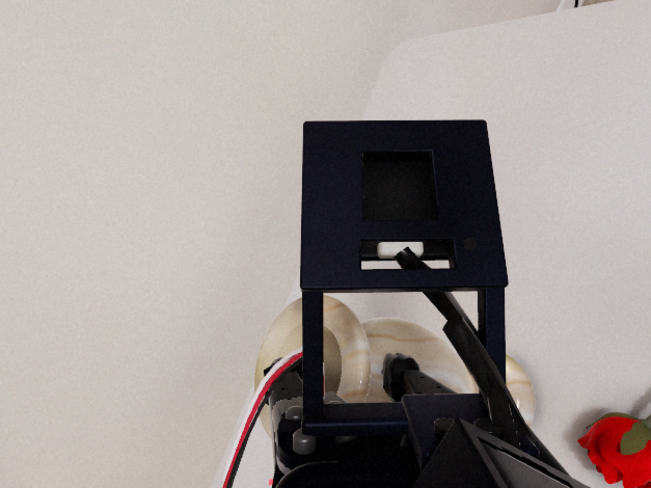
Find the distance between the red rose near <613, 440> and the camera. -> ~23.7 cm
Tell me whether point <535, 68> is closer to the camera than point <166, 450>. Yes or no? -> yes
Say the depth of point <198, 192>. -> ~75.4 cm
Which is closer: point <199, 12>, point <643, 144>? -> point <643, 144>
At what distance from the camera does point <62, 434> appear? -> ~74.5 cm
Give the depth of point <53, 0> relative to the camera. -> ~55.8 cm
